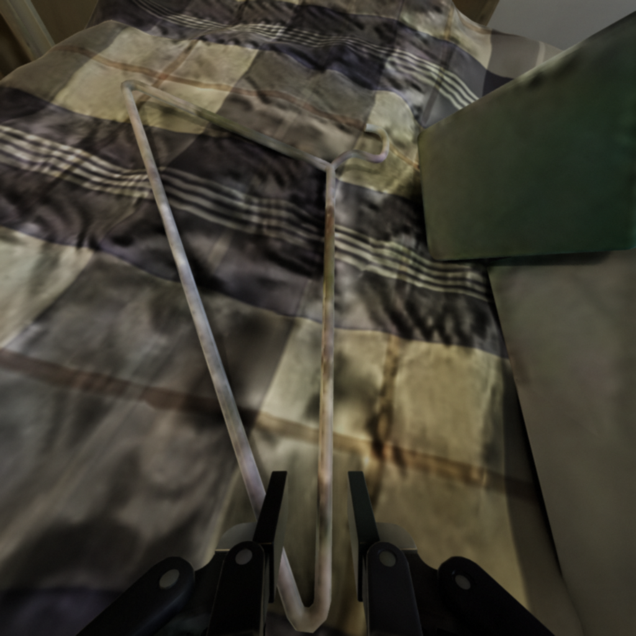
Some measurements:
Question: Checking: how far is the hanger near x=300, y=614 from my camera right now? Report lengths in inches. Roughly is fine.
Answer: 5 in.

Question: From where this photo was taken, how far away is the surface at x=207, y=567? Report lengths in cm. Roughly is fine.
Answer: 8 cm.

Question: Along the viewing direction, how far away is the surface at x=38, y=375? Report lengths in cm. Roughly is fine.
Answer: 14 cm.

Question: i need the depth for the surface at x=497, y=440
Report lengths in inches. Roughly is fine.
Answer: 6 in.

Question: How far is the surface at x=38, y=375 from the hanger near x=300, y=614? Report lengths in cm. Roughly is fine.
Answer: 18 cm.

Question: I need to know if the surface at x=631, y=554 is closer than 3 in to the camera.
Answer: No.

